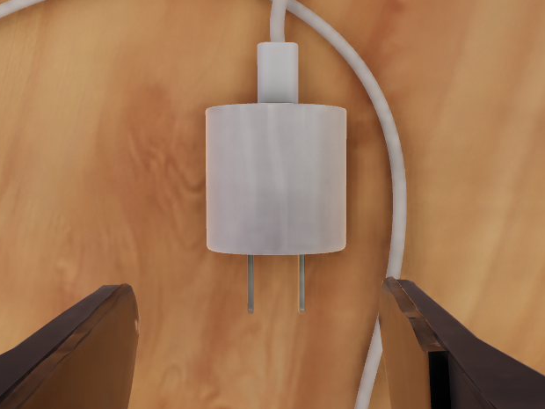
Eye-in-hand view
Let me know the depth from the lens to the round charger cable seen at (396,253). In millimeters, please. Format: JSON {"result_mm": 198}
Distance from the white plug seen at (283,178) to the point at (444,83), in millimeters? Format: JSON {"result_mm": 53}
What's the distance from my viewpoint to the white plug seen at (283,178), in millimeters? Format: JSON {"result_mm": 179}
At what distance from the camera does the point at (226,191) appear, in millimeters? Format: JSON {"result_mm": 184}
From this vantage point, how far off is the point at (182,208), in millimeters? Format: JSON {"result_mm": 223}
